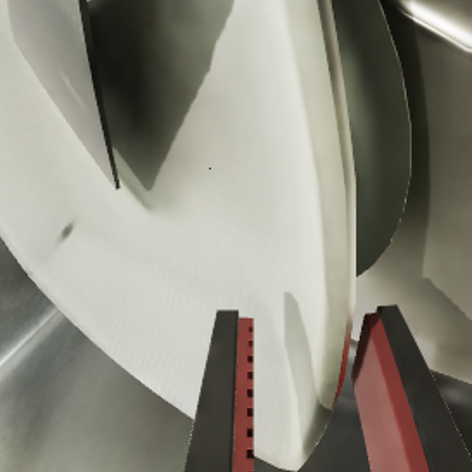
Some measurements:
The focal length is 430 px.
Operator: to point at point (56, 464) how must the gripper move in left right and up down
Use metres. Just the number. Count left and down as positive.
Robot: [+0.132, +0.169]
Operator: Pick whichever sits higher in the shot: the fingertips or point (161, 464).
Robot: the fingertips
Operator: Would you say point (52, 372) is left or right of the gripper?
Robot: left
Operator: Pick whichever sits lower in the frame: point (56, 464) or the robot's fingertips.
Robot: point (56, 464)
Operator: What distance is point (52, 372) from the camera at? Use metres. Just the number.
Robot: 0.275
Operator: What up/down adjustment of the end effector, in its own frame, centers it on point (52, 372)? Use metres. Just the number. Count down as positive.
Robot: +0.173
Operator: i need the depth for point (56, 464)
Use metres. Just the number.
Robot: 0.201
